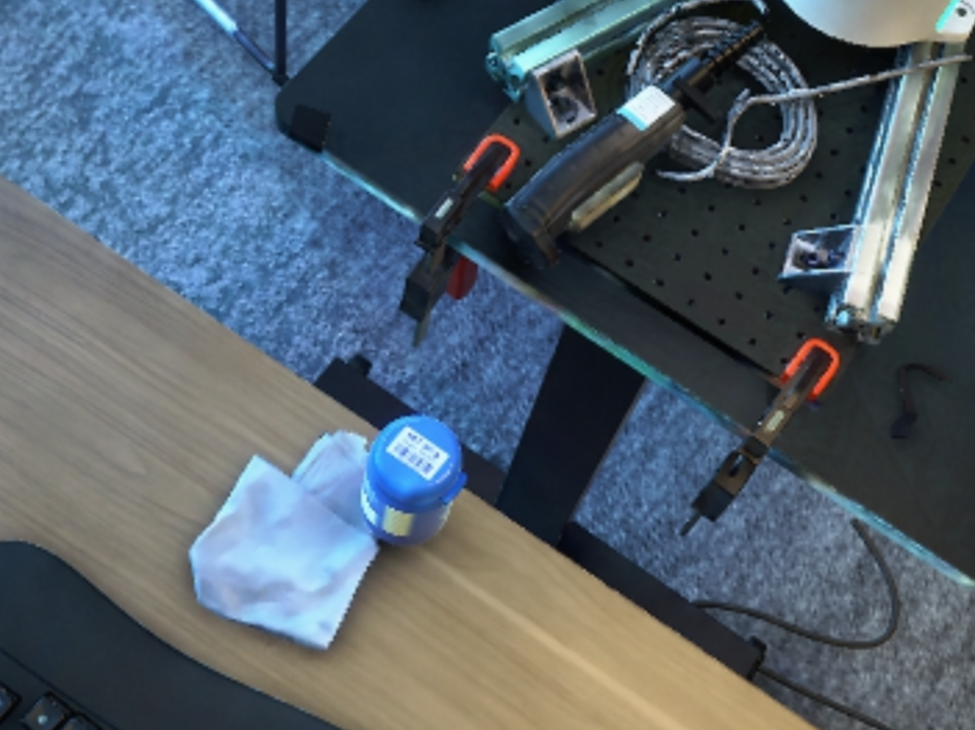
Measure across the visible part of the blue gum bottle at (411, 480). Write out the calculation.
Actual size ≈ 5.6 cm
Edges: (366, 458), (452, 500)
Size in the image = √((452 − 366)² + (500 − 458)²) = 96 px
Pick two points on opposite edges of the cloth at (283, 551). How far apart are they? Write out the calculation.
Actual size ≈ 14.1 cm
Edges: (246, 623), (346, 430)
Size in the image = √((346 − 246)² + (623 − 430)²) = 217 px
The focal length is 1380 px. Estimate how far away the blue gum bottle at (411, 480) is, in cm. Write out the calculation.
Distance from the camera = focal length × actual size / size in the image = 1380 × 5.6 / 96 = 80.5 cm
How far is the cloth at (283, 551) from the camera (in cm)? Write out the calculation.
Distance from the camera = focal length × actual size / size in the image = 1380 × 14.1 / 217 = 89.7 cm
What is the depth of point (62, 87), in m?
1.84
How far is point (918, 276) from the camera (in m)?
1.01
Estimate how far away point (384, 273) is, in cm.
179.7
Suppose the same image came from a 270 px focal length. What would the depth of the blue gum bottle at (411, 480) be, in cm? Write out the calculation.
Distance from the camera = focal length × actual size / size in the image = 270 × 5.6 / 96 = 15.8 cm
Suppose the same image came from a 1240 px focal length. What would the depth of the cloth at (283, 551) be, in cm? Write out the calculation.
Distance from the camera = focal length × actual size / size in the image = 1240 × 14.1 / 217 = 80.6 cm
